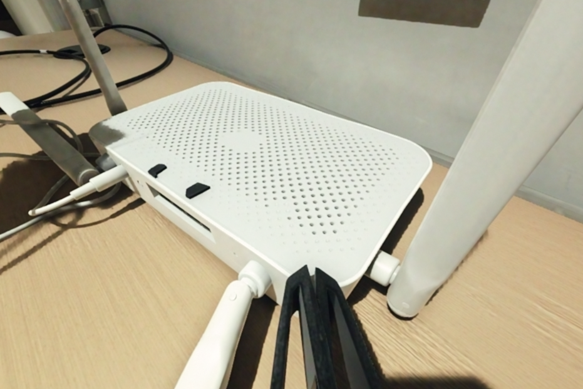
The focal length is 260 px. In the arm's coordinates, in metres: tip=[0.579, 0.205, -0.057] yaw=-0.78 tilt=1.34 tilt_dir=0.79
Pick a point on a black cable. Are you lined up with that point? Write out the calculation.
Black cable: pixel (35, 104)
Spot straight below the gripper: (305, 329)
Gap right in the picture ≈ -0.277 m
Gap up in the picture ≈ 0.228 m
Picture right, in the arm's axes = (cos(yaw), sin(yaw)) = (cos(-0.78), sin(-0.78)) = (0.711, -0.703)
Picture up, in the arm's axes = (-sin(yaw), cos(yaw)) = (0.703, 0.711)
Move = gap right × picture right + gap up × picture up = -0.277 × (0.711, -0.703) + 0.228 × (0.703, 0.711) = (-0.037, 0.357) m
Goal = tip + move = (0.579, 0.205) + (-0.037, 0.357) = (0.542, 0.562) m
Distance to move = √((-0.037)² + 0.357²) = 0.359 m
Lined up (within 0.02 m)? 0.359 ≥ 0.02, so no
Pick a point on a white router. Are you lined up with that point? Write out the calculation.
White router: pixel (267, 160)
Spot straight below the gripper: (305, 329)
Gap right in the picture ≈ -0.019 m
Gap up in the picture ≈ 0.076 m
Picture right, in the arm's axes = (cos(yaw), sin(yaw)) = (cos(-0.78), sin(-0.78)) = (0.711, -0.703)
Picture up, in the arm's axes = (-sin(yaw), cos(yaw)) = (0.703, 0.711)
Move = gap right × picture right + gap up × picture up = -0.019 × (0.711, -0.703) + 0.076 × (0.703, 0.711) = (0.040, 0.067) m
Goal = tip + move = (0.579, 0.205) + (0.040, 0.067) = (0.619, 0.272) m
Distance to move = √(0.040² + 0.067²) = 0.078 m
Lined up (within 0.02 m)? 0.078 ≥ 0.02, so no
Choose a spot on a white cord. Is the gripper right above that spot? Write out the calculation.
White cord: pixel (29, 224)
Spot straight below the gripper: (305, 329)
Gap right in the picture ≈ -0.164 m
Gap up in the picture ≈ 0.060 m
Picture right, in the arm's axes = (cos(yaw), sin(yaw)) = (cos(-0.78), sin(-0.78)) = (0.711, -0.703)
Picture up, in the arm's axes = (-sin(yaw), cos(yaw)) = (0.703, 0.711)
Move = gap right × picture right + gap up × picture up = -0.164 × (0.711, -0.703) + 0.060 × (0.703, 0.711) = (-0.074, 0.158) m
Goal = tip + move = (0.579, 0.205) + (-0.074, 0.158) = (0.505, 0.363) m
Distance to move = √((-0.074)² + 0.158²) = 0.174 m
Lined up (within 0.02 m)? 0.174 ≥ 0.02, so no
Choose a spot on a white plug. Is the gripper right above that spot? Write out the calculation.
White plug: pixel (99, 180)
Spot straight below the gripper: (305, 329)
Gap right in the picture ≈ -0.114 m
Gap up in the picture ≈ 0.070 m
Picture right, in the arm's axes = (cos(yaw), sin(yaw)) = (cos(-0.78), sin(-0.78)) = (0.711, -0.703)
Picture up, in the arm's axes = (-sin(yaw), cos(yaw)) = (0.703, 0.711)
Move = gap right × picture right + gap up × picture up = -0.114 × (0.711, -0.703) + 0.070 × (0.703, 0.711) = (-0.032, 0.130) m
Goal = tip + move = (0.579, 0.205) + (-0.032, 0.130) = (0.547, 0.335) m
Distance to move = √((-0.032)² + 0.130²) = 0.134 m
Lined up (within 0.02 m)? 0.134 ≥ 0.02, so no
